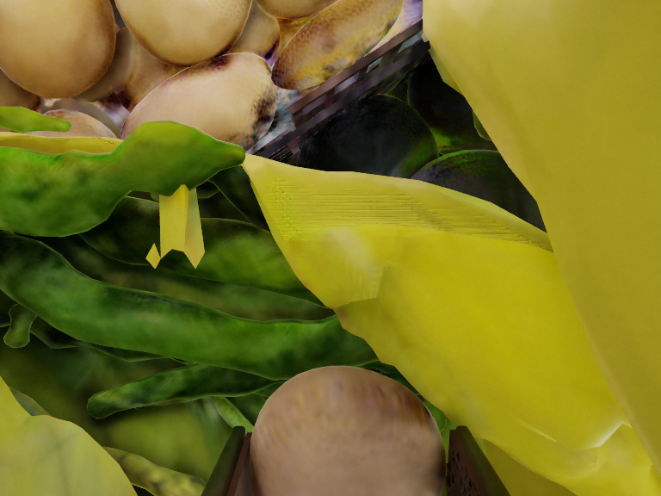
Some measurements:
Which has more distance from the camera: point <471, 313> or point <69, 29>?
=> Point <69, 29>.
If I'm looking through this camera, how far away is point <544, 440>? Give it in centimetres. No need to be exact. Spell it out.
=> Fourteen centimetres.
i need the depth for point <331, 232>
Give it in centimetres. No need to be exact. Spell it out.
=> Twelve centimetres.
